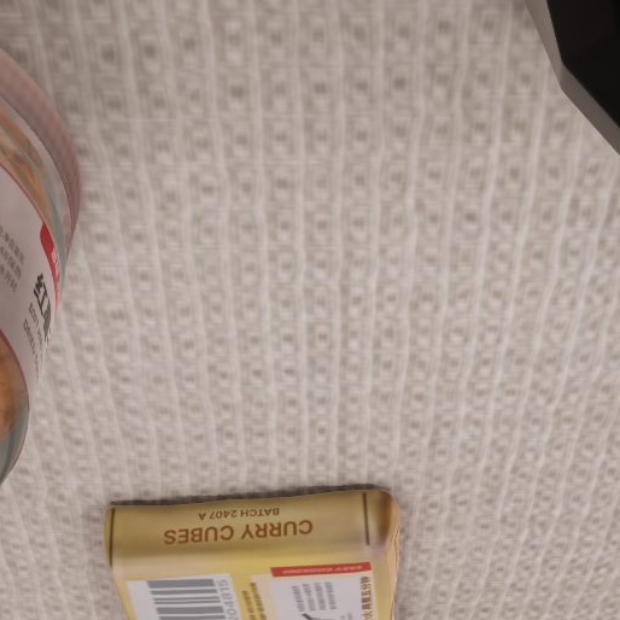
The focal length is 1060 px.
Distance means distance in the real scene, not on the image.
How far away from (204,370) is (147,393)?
1.7 cm

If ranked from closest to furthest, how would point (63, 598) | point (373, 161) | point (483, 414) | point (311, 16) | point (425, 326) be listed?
point (311, 16) < point (373, 161) < point (425, 326) < point (483, 414) < point (63, 598)

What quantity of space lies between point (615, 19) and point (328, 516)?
0.601ft

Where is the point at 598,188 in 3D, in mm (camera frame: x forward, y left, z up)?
(221, -60, 25)

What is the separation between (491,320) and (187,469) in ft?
0.304

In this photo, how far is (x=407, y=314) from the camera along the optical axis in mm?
246

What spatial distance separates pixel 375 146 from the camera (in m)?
0.212

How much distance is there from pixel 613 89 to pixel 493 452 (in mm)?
159

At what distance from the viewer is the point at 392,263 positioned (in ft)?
0.769

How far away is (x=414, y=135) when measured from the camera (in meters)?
0.211

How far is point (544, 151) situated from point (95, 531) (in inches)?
6.67

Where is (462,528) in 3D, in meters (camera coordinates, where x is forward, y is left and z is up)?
(0.306, -0.043, -0.062)

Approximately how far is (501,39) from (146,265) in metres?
0.091

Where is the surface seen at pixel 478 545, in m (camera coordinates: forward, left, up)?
(0.312, -0.049, -0.068)

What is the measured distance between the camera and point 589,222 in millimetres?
227

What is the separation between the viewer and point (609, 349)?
25.5 centimetres

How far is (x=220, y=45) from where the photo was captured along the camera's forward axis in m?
0.196

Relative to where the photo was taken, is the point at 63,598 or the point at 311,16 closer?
the point at 311,16

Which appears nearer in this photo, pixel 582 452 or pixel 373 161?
pixel 373 161

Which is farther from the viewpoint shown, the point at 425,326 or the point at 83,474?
the point at 83,474

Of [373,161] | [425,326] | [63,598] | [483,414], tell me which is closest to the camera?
[373,161]

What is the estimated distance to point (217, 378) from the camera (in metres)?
0.260

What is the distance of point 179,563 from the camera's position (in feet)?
0.931
